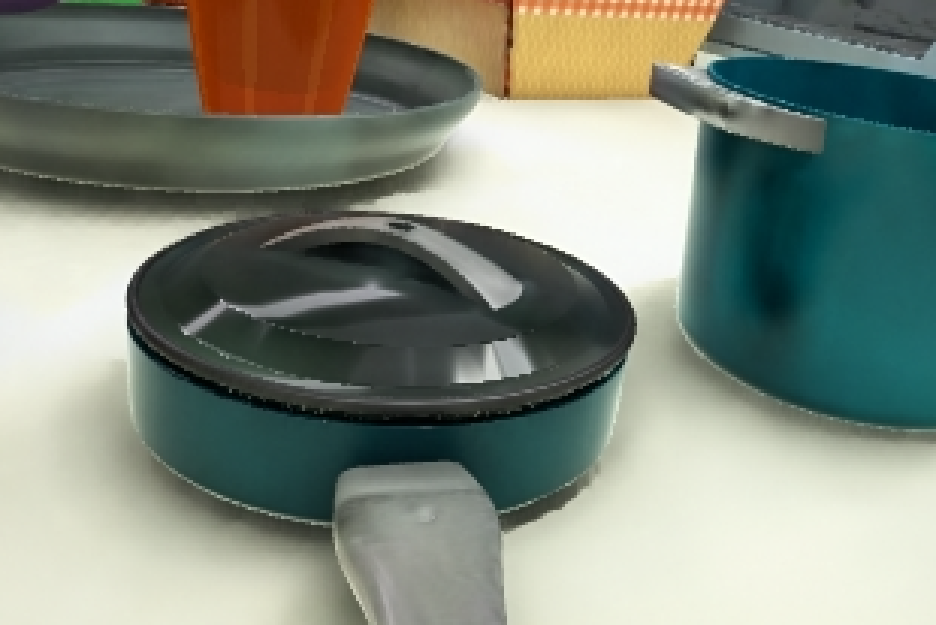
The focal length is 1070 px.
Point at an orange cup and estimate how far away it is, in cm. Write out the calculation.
Position in the image: (237, 13)
Opposite edges: (190, 21), (361, 44)
Apparent span = √((361 − 190)² + (44 − 21)²) = 173 px
Physical span ≈ 6.6 cm
Depth = focal length × physical span / apparent span = 1070 × 6.6 / 173 = 40.8 cm
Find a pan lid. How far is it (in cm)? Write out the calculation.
Position in the image: (484, 312)
Opposite edges: (127, 315), (636, 315)
Apparent span = 636 − 127 = 509 px
Physical span ≈ 10.9 cm
Depth = focal length × physical span / apparent span = 1070 × 10.9 / 509 = 22.9 cm
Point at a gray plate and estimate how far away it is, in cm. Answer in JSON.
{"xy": [134, 64], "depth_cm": 55.3}
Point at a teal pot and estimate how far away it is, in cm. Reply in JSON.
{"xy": [859, 188], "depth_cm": 26.3}
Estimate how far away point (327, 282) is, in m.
0.229
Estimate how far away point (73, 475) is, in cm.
21.6
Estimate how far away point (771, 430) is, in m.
0.277
